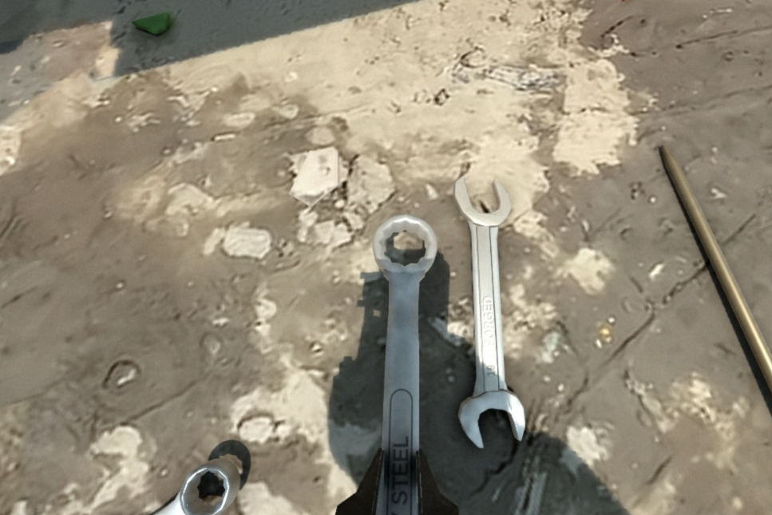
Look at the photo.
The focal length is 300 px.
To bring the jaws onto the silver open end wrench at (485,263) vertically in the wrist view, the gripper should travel 7.1 cm up.
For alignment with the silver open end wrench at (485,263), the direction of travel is right.
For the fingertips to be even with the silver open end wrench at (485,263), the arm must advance 7.6 cm.
